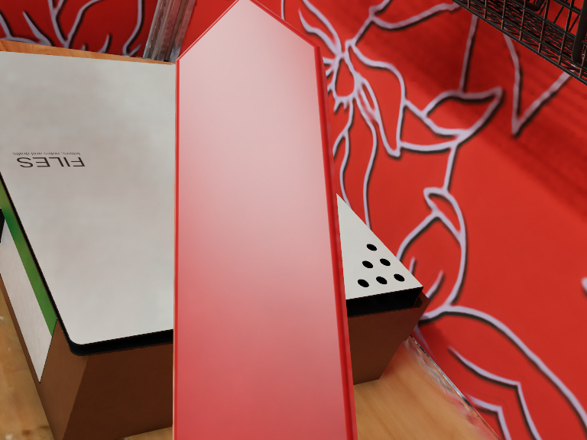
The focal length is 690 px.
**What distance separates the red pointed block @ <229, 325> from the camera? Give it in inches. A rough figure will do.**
4in.

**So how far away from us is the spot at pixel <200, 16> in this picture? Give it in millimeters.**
860mm.

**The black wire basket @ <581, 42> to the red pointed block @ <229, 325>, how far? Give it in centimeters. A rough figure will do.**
27cm.

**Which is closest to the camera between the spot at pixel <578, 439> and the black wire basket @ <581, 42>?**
The black wire basket @ <581, 42>.

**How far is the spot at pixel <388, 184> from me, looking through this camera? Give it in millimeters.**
613mm.

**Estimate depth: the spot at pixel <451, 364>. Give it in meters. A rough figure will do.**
0.56m.

